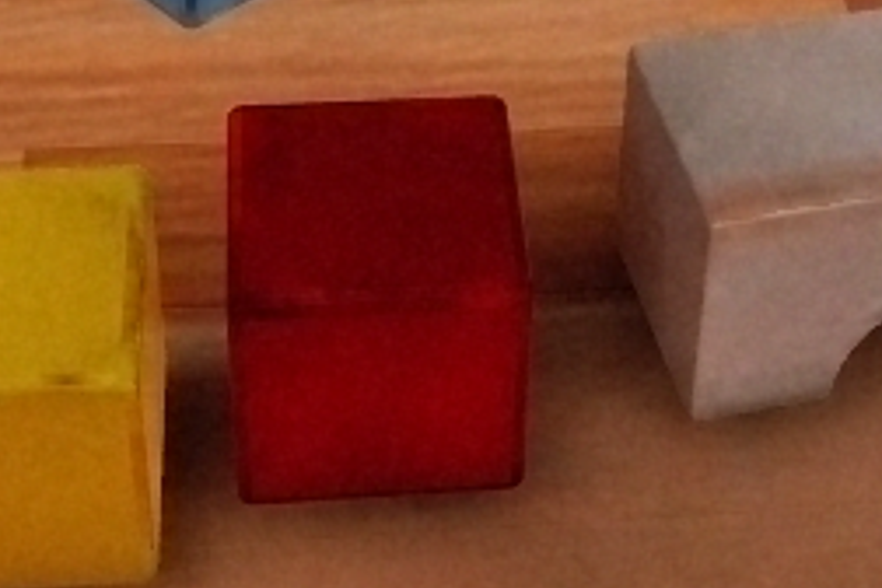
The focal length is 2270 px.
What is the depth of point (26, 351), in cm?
20.6
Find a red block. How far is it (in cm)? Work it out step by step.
Position in the image: (425, 334)
Edges: (371, 101), (387, 496)
Apparent size = √((387 − 371)² + (496 − 101)²) = 395 px
Physical size ≈ 4.0 cm
Depth = focal length × physical size ÷ apparent size = 2270 × 4.0 ÷ 395 = 23.0 cm
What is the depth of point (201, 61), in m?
0.286
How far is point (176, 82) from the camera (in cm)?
28.2
